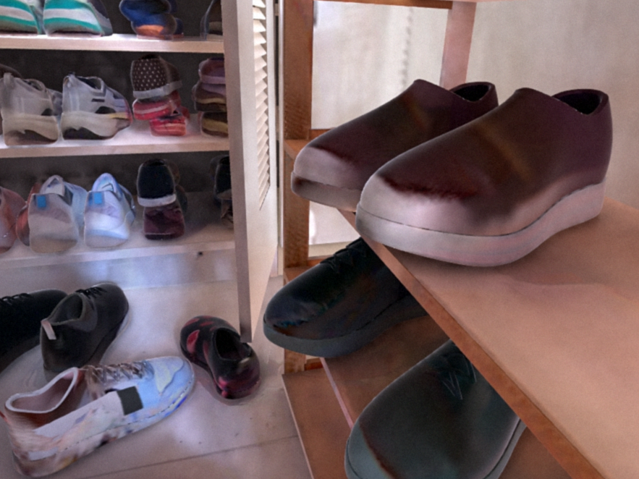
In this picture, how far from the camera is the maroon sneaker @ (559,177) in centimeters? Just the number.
32.1

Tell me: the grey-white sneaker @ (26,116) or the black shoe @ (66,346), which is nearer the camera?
black shoe

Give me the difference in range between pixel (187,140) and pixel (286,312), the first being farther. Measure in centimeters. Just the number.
49.5

